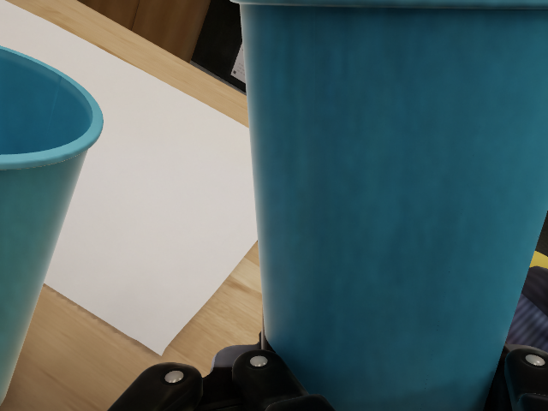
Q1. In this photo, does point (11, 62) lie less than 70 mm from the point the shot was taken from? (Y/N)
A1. N

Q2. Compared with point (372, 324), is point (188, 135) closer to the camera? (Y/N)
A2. N

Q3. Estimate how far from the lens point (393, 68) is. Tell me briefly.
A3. About 78 mm from the camera.

